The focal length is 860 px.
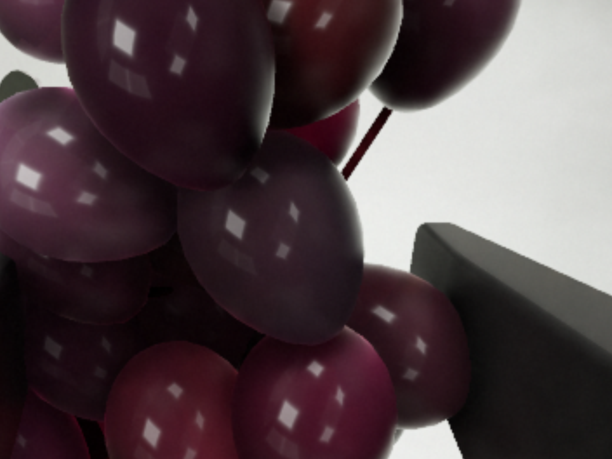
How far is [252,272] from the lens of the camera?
3.01 inches

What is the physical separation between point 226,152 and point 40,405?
0.053 meters

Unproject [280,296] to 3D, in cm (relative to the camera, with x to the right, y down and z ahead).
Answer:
(-0.2, 0.6, 7.8)

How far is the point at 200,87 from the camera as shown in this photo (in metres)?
0.062

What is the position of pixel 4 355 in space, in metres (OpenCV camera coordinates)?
(-0.032, 0.013, 0.087)

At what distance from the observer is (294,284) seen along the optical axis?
0.253ft

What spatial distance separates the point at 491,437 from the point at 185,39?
0.057 meters

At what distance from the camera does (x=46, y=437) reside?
102mm

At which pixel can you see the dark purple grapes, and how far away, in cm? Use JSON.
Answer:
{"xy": [246, 120], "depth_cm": 6.6}

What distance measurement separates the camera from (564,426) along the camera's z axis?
8.2 cm

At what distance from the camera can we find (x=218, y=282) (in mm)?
79

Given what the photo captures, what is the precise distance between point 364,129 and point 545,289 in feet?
0.576

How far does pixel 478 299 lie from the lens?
95 mm

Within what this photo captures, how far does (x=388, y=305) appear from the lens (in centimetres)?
9.6
